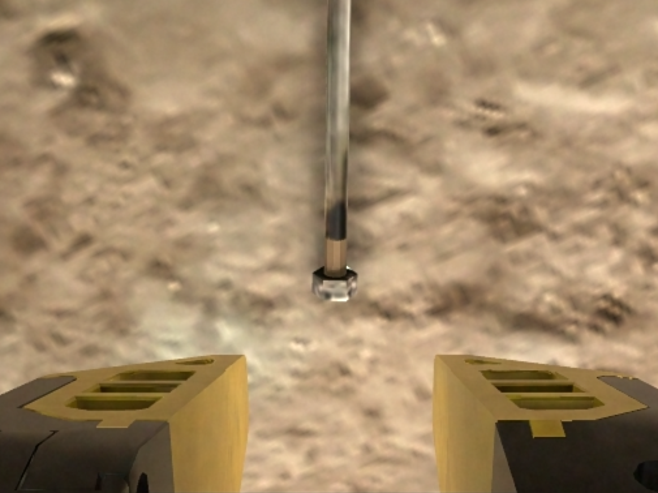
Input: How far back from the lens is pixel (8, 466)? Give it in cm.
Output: The camera is 11 cm from pixel (8, 466).
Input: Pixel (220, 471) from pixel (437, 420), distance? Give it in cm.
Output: Around 4 cm, point to point.
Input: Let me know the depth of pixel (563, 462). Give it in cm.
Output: Around 12 cm.
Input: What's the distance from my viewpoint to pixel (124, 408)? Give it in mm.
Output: About 141 mm from the camera.
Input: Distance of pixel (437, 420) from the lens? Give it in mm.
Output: The depth is 182 mm.
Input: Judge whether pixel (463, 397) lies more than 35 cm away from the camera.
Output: no
